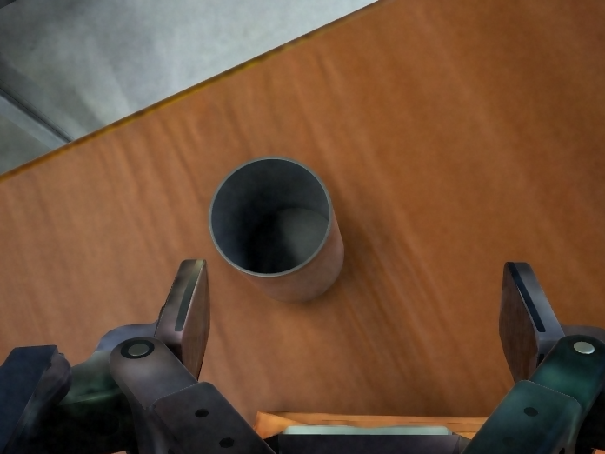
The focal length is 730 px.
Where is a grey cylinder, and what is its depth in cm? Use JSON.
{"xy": [291, 204], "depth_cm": 31.4}
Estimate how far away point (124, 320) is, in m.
0.32
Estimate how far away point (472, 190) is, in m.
0.32
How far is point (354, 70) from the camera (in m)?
0.33
